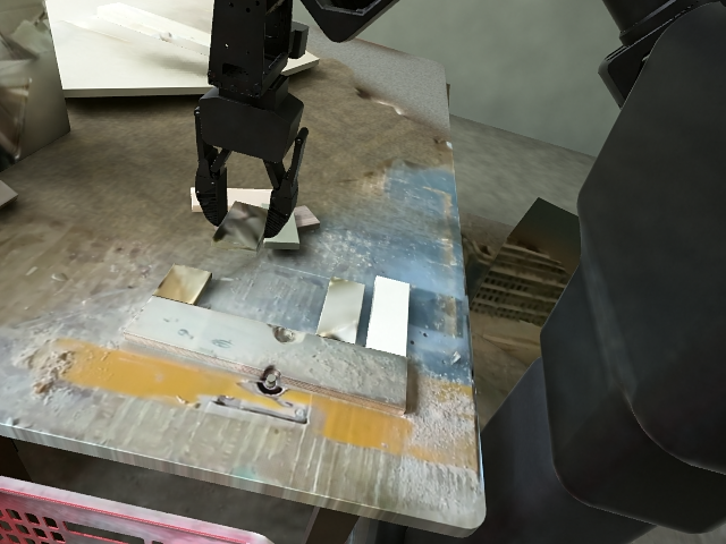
<question>The point at (268, 117) or the block at (243, 235), which one's closer?</question>
<answer>The point at (268, 117)</answer>
<question>From where this photo was taken, how far away is the point at (575, 256) (m)?</question>
<answer>~1.535 meters</answer>
<question>I'd like to know which is nearer the camera: the point at (626, 248) or the point at (188, 350).</question>
<answer>The point at (626, 248)</answer>
<question>Is the point at (503, 337) or is the point at (394, 360) the farther one from the camera?</question>
<answer>The point at (503, 337)</answer>
<question>camera to the point at (613, 313) distance pls
(Unit: m)</question>
<answer>~0.347 meters</answer>
<question>What's the length of the vector from the point at (503, 337) to the block at (243, 235) (m)?</question>
<answer>~1.404 meters</answer>
<question>How much is the distance from the point at (394, 360) to the point at (188, 350) (m)?</question>
<answer>~0.223 meters</answer>
